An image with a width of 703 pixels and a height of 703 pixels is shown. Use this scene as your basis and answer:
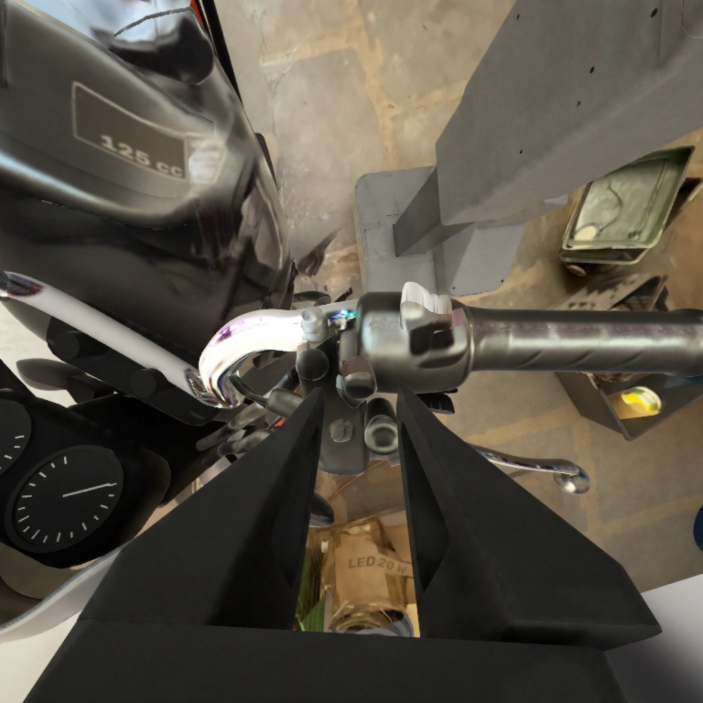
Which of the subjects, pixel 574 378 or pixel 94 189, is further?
pixel 574 378

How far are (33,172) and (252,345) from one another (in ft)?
0.990

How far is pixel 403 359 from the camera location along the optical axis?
11.8cm

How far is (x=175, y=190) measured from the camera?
0.925ft

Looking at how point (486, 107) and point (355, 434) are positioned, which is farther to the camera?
point (486, 107)

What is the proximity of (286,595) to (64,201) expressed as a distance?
37.3 cm

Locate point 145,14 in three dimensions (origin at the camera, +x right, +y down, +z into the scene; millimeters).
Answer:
(-202, -330, 258)

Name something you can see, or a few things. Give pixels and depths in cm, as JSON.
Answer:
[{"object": "container", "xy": [654, 402], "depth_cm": 109.6}, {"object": "handlebar", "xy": [353, 370], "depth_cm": 10.7}]

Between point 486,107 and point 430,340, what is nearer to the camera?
point 430,340

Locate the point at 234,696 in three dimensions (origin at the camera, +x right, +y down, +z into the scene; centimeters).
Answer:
(-1.3, 4.0, 3.0)

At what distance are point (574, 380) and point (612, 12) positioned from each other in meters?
1.473

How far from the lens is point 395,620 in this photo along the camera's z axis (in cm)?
101.9

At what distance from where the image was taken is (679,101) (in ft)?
0.718

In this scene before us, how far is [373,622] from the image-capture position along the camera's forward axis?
0.996 metres

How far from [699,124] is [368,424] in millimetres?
449

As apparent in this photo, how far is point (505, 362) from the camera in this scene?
0.443 feet

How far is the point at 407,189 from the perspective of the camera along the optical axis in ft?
3.283

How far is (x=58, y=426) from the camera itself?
0.764 feet
